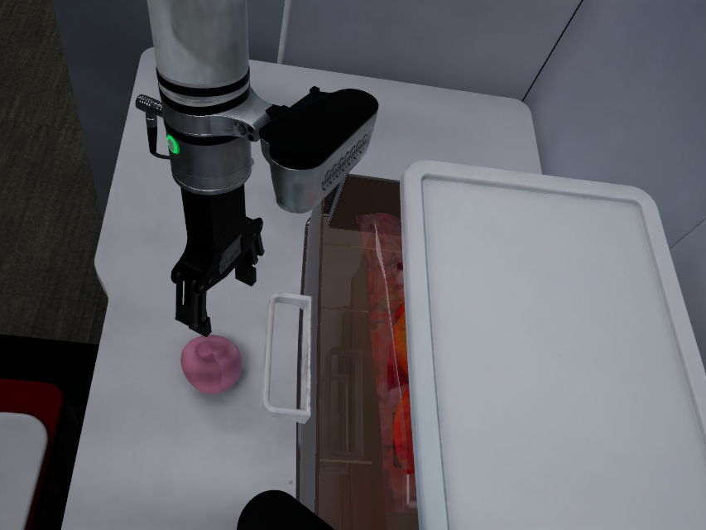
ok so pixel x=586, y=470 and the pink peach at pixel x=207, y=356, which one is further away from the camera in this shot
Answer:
pink peach at pixel x=207, y=356
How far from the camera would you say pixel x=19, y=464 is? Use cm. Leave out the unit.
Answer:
104.3
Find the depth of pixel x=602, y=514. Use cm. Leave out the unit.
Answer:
44.3
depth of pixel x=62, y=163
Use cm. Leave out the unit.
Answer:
169.3
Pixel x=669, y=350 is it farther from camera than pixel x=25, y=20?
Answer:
No.
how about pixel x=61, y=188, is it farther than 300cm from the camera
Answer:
No.
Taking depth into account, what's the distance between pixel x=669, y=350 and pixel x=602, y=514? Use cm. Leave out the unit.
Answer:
15.1
